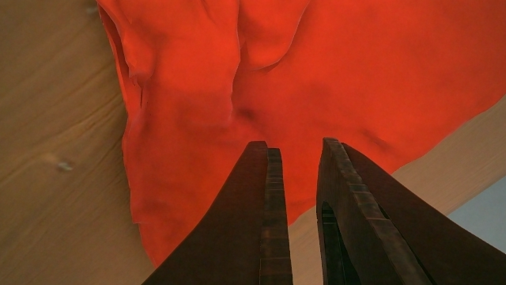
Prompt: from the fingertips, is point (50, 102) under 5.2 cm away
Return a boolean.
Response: False

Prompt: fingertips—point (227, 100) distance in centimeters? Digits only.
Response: 6.9

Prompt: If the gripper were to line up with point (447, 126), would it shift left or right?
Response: right

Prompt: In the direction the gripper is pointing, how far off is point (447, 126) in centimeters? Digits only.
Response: 11.5

